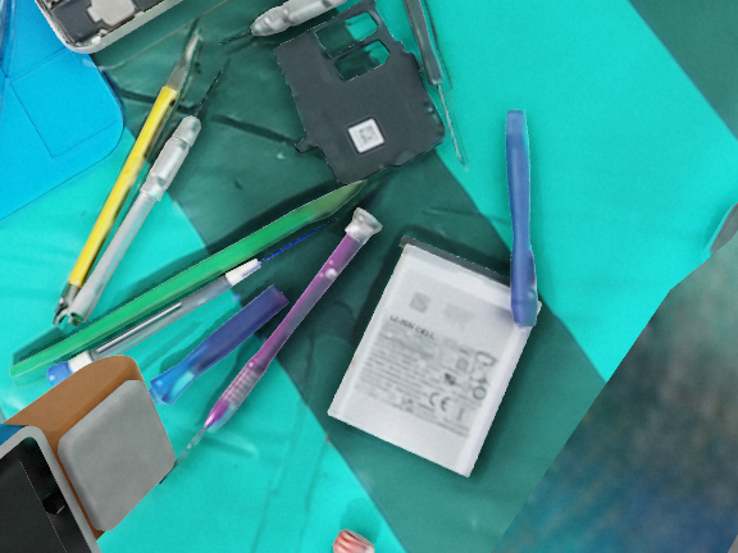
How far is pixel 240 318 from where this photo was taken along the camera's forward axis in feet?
1.028

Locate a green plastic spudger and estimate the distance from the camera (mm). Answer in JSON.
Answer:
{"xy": [130, 314], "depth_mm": 319}

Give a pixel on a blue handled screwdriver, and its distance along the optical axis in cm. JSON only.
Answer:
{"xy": [209, 356], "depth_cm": 31.1}

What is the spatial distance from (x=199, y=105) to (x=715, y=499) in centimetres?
31.1

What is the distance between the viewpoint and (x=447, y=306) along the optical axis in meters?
0.316

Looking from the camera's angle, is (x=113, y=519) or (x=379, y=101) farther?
(x=379, y=101)

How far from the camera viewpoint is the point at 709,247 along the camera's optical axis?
31.4 cm

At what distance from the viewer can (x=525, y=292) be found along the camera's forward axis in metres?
0.312

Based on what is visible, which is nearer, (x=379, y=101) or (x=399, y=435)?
(x=399, y=435)

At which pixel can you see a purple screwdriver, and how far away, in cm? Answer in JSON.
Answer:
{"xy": [218, 417], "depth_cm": 31.0}

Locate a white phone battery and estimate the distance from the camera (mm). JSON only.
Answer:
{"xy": [441, 327], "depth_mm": 315}

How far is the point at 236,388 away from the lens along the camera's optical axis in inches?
12.23

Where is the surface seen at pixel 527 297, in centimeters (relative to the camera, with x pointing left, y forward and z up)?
(-5.5, 31.2, -0.7)

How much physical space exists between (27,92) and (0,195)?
41 mm

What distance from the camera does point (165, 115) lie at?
33.4 cm

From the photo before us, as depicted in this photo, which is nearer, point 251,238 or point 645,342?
point 645,342

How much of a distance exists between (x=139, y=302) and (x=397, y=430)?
0.102 meters

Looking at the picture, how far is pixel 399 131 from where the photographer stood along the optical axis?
1.086ft

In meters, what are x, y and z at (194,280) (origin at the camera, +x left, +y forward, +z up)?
(0.062, 0.321, -0.002)

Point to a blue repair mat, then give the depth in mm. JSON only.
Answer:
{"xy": [32, 122], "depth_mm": 336}

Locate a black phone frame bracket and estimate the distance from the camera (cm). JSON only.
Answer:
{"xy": [386, 119], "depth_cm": 33.2}

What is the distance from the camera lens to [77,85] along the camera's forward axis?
33.9 centimetres

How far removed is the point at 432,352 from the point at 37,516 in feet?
0.557
